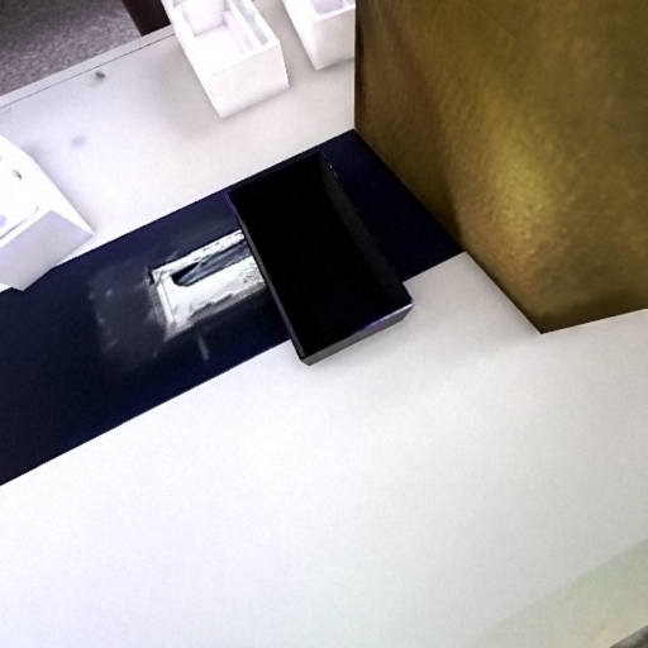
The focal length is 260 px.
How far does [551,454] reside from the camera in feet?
0.713

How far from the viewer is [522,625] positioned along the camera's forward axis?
0.628 ft

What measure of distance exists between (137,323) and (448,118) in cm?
33.6

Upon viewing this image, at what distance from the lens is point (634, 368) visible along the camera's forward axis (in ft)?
0.751

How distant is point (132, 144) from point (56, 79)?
19.5 cm

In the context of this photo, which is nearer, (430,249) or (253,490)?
(253,490)

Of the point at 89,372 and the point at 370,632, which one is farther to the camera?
the point at 89,372

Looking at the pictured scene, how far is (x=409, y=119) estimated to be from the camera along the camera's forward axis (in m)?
0.234

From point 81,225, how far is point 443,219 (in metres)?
0.393

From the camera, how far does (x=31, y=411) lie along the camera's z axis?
25.9 cm

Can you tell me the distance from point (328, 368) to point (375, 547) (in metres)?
0.146

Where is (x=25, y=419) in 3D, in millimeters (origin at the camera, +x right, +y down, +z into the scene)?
(-291, 93, 257)

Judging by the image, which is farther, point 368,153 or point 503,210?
point 368,153

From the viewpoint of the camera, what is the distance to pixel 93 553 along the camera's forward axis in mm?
224

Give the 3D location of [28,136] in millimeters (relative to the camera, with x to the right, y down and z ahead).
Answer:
(-401, -255, 358)

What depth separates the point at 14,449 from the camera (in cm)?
25.1

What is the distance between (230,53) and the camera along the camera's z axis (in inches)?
14.36
